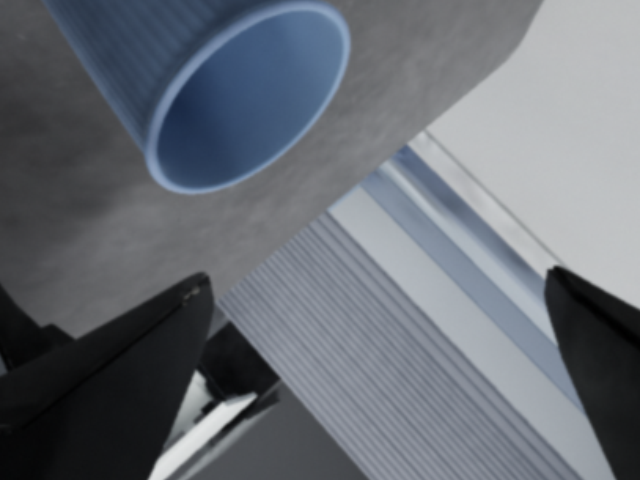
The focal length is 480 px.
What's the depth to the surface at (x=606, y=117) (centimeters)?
70.9 centimeters
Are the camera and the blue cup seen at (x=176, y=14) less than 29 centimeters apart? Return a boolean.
true
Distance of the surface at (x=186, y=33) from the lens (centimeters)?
13.4 centimeters
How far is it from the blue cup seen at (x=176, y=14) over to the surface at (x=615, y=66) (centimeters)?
70.2 centimeters
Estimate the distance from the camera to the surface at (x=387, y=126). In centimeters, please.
62.9 centimeters
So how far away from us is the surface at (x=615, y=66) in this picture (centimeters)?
63.2 centimeters
